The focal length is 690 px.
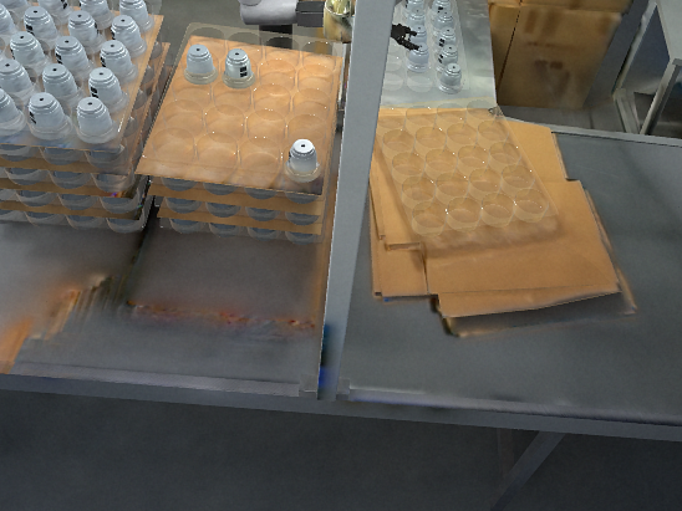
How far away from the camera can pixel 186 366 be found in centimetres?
168.5

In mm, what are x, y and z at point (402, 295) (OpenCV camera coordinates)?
(166, 107, 1839)

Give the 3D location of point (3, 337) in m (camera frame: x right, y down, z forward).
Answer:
(-0.806, 0.197, 1.704)

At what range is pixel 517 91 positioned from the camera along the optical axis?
3493mm

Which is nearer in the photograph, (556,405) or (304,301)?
(556,405)

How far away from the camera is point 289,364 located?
5.588ft

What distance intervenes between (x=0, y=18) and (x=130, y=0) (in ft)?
1.03

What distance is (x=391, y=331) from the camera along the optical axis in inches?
70.09

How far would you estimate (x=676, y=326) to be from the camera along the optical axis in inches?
72.68

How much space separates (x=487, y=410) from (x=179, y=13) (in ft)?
9.92

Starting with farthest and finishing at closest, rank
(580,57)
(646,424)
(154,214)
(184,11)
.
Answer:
(184,11) → (580,57) → (154,214) → (646,424)

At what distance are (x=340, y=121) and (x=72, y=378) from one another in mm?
1137

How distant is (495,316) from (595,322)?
0.915 ft

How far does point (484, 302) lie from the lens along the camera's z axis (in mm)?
1816

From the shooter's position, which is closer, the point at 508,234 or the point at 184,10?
the point at 508,234

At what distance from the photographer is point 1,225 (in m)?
1.91

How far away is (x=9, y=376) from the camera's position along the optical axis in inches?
64.88
